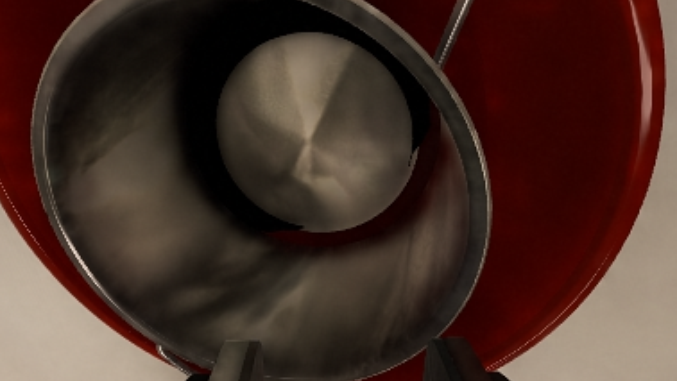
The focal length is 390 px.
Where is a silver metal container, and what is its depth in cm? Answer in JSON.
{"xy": [393, 278], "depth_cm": 11.8}
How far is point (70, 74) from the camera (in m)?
0.074
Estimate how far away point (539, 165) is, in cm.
10.3
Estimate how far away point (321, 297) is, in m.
0.130
